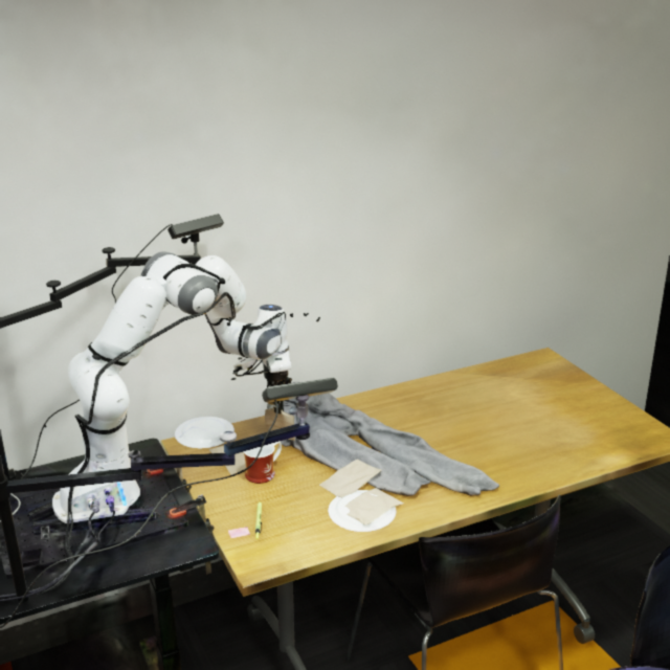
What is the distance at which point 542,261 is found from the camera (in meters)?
3.53

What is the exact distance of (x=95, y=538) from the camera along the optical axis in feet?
7.24

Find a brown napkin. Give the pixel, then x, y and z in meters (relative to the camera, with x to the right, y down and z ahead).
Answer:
[359, 511], at (0.069, 0.491, 2.556)

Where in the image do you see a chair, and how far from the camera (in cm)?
(526,560), 260.6 cm

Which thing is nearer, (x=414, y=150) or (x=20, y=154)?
(x=20, y=154)

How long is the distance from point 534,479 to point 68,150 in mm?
1639

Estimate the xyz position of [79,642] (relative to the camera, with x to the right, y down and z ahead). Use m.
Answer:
(-0.891, 1.070, 3.195)

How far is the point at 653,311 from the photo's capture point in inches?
154.83

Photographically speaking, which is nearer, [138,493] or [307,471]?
[138,493]

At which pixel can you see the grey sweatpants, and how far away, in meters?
(388, 445), 2.823 meters

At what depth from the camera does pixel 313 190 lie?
2.95 metres

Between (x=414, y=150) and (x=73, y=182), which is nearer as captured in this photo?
(x=73, y=182)

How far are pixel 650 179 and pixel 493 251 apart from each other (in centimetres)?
76.0

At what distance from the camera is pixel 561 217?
348.5cm

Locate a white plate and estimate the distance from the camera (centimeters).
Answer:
[195, 434], 291.5 centimeters

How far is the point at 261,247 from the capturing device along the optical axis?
294.8cm

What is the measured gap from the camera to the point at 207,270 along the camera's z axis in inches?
90.53

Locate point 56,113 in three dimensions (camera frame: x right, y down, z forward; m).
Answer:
(-0.760, -0.603, 2.501)

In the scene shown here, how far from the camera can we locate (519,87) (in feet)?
10.39

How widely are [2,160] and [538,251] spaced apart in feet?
6.45

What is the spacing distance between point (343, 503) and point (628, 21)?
201.1 centimetres
